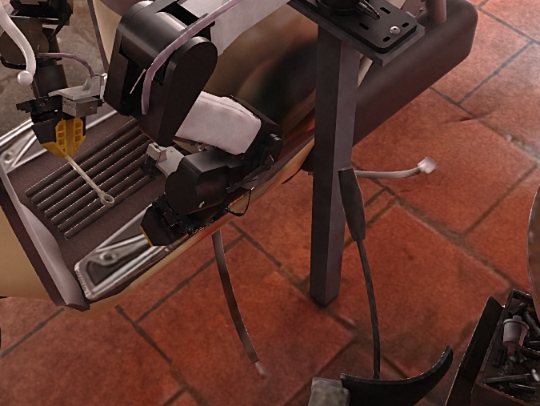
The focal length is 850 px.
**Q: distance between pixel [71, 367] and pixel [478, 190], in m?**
About 0.92m

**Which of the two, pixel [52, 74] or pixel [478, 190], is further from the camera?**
Pixel [478, 190]

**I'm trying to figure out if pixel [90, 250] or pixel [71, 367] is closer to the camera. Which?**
Pixel [90, 250]

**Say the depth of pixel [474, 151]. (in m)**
About 1.92m

